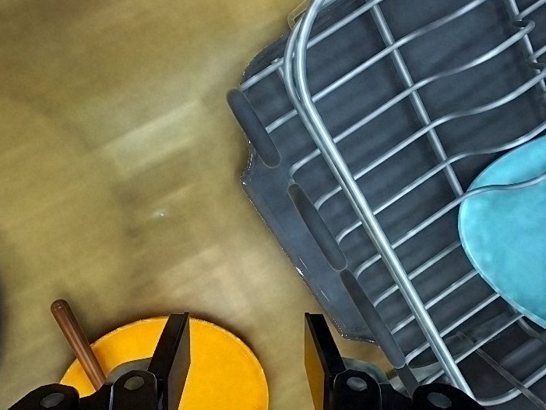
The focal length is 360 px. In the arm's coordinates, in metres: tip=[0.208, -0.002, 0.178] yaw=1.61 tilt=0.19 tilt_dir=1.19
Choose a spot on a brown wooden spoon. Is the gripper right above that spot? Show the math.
Brown wooden spoon: at (90, 365)
Going straight down, the gripper lands at: (214, 220)
Gap right in the picture ≈ -0.098 m
Gap up in the picture ≈ -0.104 m
Picture right, in the arm's axes = (cos(yaw), sin(yaw)) = (cos(1.61), sin(1.61)) = (-0.039, 0.999)
Picture up, in the arm's axes = (-sin(yaw), cos(yaw)) = (-0.999, -0.039)
Move = gap right × picture right + gap up × picture up = -0.098 × (-0.039, 0.999) + (-0.104) × (-0.999, -0.039) = (0.108, -0.094) m
Goal = tip + move = (0.208, -0.002) + (0.108, -0.094) = (0.316, -0.096) m
Length of the move = √(0.108² + (-0.094)²) = 0.143 m
Lined up (within 0.02 m)? 0.143 ≥ 0.02, so no
